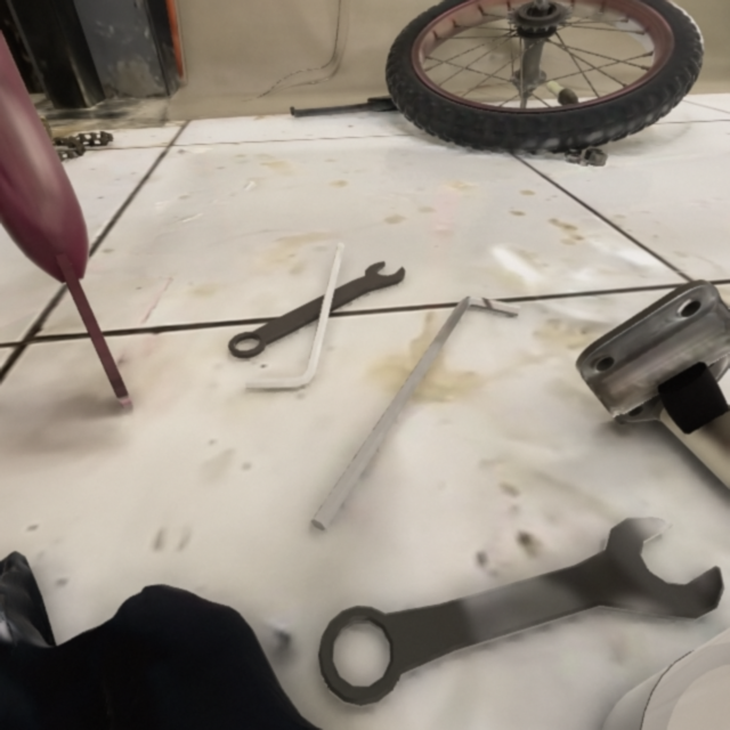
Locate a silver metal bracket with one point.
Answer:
(679, 359)

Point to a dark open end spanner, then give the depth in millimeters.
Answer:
(570, 597), 133 millimeters

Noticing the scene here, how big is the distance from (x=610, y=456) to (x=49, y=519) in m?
0.220

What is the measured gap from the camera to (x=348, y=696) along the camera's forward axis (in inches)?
4.54

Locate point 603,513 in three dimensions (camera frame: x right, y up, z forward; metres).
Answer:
(0.088, -0.055, 0.159)

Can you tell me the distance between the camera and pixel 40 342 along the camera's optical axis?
24.0cm

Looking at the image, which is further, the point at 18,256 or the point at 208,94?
the point at 208,94

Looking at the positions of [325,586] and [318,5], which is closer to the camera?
[325,586]

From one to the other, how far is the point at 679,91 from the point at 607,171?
0.460ft

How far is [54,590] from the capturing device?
14.1cm

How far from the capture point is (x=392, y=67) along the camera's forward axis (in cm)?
56.7

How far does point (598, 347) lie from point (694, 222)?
291 mm

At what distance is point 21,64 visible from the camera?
80.0cm

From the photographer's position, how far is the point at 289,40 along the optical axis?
2.591ft

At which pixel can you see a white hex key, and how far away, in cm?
[325, 305], 24.9 cm

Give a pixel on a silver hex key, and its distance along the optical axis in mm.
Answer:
(374, 440), 179 mm

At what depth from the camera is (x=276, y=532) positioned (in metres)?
0.155

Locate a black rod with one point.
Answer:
[372, 103]

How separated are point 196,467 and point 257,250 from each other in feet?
0.637

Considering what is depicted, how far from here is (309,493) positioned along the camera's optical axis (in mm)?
167

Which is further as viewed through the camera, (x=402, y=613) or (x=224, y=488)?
(x=224, y=488)

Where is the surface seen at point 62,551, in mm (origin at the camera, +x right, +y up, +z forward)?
(-106, -65, 151)
